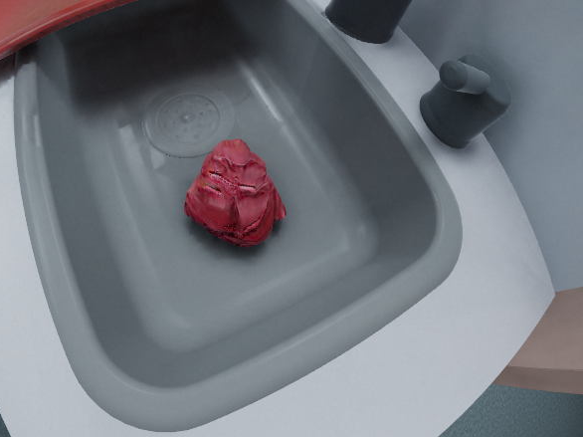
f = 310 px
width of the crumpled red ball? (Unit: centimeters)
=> About 4.5 cm across.
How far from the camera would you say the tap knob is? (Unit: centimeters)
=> About 9.8 cm from the camera.
